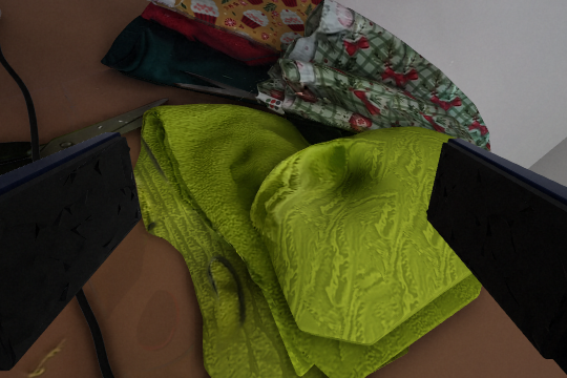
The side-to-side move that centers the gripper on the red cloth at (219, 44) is 7.7 cm to the left.
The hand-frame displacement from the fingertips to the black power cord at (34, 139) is 17.7 cm to the left, 2.1 cm down and 13.6 cm forward.
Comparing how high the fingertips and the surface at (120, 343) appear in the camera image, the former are higher.
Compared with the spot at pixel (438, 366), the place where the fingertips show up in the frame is higher.
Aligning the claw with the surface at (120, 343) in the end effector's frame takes 9.5 cm to the left and 11.4 cm down.
